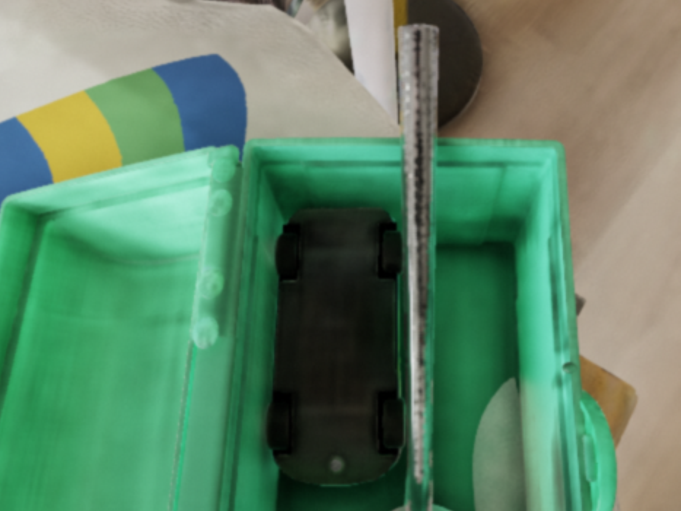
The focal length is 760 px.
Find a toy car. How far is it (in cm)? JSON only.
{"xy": [357, 292], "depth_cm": 19.2}
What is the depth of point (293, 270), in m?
0.20
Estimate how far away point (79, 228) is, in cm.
21.6
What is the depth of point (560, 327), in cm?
16.6
